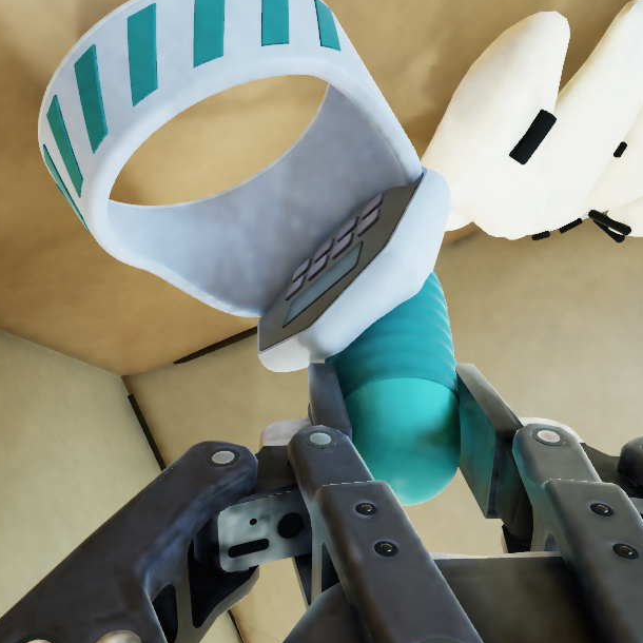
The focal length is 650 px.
Input: How much distance separates the camera from the spot at (459,135)? Tell me briefly.
Output: Depth: 8.9 inches.
Input: the depth at the teal handled hand controller @ (330,209)? Tell me briefly.
Output: Approximately 7.9 inches.
Input: Depth-wise, the spot at (77,191) or the spot at (235,578): which comes first? Tell me briefly.
Output: That would be the spot at (235,578).
Input: Which of the spot at (21,42) and the spot at (190,530) is at the greater distance from the camera? Tell me briefly.
Output: Looks like the spot at (21,42).
Input: depth of the spot at (249,589)
Tell me briefly.
Output: It's roughly 4.8 inches from the lens.
